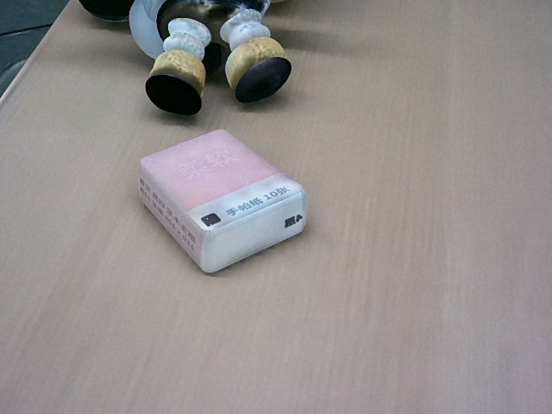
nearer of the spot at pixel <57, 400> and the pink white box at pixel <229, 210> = spot at pixel <57, 400>
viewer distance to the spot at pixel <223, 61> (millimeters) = 630
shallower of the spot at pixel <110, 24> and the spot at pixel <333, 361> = spot at pixel <333, 361>
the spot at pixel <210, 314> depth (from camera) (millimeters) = 470
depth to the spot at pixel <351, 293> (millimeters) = 486
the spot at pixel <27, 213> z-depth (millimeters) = 523
